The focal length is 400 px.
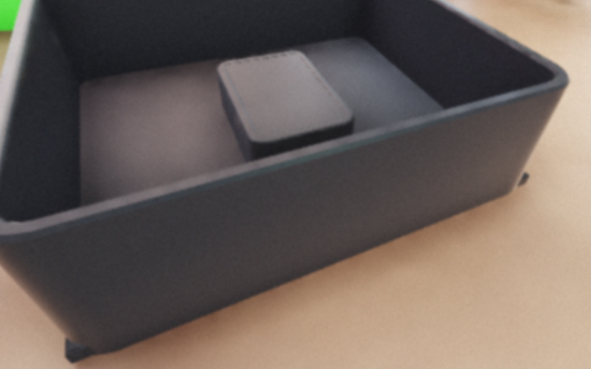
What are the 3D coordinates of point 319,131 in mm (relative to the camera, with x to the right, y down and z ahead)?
(4, -9, 68)

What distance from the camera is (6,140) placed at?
51 mm

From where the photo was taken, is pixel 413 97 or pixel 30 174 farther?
pixel 413 97

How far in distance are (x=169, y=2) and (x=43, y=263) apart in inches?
2.89

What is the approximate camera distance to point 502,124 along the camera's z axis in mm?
57

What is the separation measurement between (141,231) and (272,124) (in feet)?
0.104

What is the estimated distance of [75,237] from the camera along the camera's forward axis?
42 mm

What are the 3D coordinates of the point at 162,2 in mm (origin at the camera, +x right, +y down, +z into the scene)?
(-31, -44, 95)

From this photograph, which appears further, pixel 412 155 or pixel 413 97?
pixel 413 97

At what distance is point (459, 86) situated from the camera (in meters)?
0.084

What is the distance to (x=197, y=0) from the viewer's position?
97 millimetres

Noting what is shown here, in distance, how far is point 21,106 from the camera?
5.8cm

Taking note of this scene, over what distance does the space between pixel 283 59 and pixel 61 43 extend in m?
0.049

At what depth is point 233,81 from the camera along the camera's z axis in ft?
0.262

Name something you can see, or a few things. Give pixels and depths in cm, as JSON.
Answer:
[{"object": "small black open box", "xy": [87, 68], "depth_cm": 10.0}]

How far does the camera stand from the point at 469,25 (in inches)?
2.98

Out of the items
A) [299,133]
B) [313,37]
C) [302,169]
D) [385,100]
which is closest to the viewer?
[302,169]

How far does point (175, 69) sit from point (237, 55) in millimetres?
17
